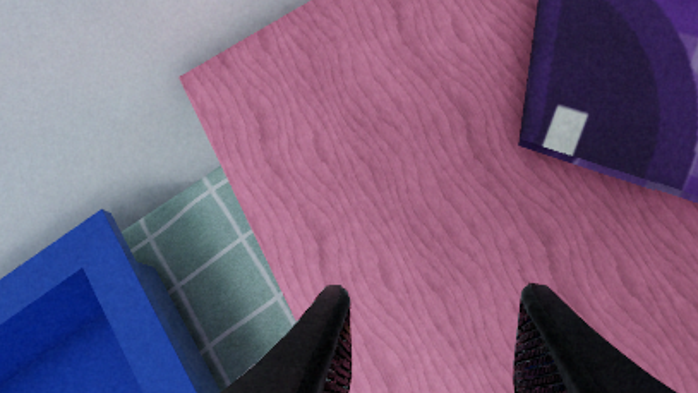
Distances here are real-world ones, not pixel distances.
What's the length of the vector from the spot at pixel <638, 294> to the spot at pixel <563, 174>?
Close to 5.4 cm.
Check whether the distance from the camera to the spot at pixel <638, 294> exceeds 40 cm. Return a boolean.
false
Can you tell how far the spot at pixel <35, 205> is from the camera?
I'd estimate 31.1 cm.
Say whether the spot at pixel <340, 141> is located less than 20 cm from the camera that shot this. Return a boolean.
false
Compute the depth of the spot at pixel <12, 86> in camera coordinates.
The depth is 24.5 cm.
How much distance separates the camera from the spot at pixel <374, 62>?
The spot at pixel <374, 62> sits about 25.7 cm away.
